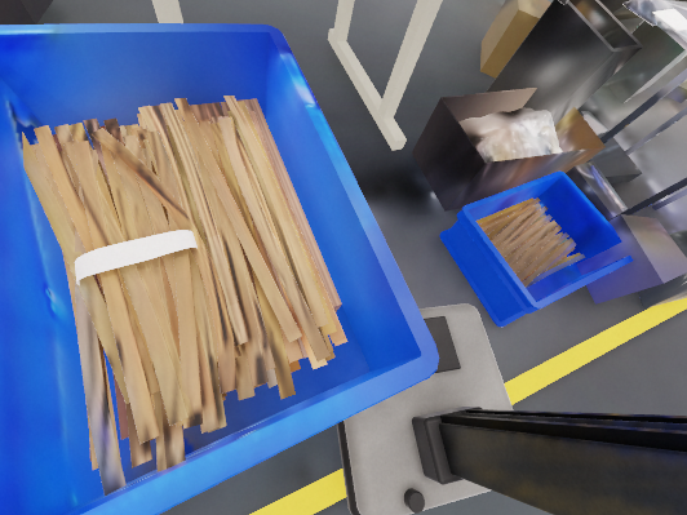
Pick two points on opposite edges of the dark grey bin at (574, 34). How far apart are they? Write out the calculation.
True size ≈ 37.9 cm
Opposite edges: (529, 33), (591, 95)
Apparent size = √((591 − 529)² + (95 − 33)²) = 88 px
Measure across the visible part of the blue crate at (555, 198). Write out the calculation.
True size ≈ 60.1 cm
Opposite edges: (465, 276), (596, 208)
Apparent size = √((596 − 465)² + (276 − 208)²) = 148 px
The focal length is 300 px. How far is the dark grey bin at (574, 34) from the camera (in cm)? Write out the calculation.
Depth = focal length × true size ÷ apparent size = 300 × 37.9 ÷ 88 = 129.2 cm
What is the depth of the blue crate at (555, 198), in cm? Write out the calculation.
Depth = focal length × true size ÷ apparent size = 300 × 60.1 ÷ 148 = 121.8 cm
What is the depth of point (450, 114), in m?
1.175
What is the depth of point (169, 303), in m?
0.358
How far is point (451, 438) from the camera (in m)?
0.642
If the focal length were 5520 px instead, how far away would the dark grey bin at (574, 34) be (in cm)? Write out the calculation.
Depth = focal length × true size ÷ apparent size = 5520 × 37.9 ÷ 88 = 2377.4 cm
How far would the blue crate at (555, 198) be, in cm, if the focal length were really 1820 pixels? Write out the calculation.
Depth = focal length × true size ÷ apparent size = 1820 × 60.1 ÷ 148 = 739.1 cm
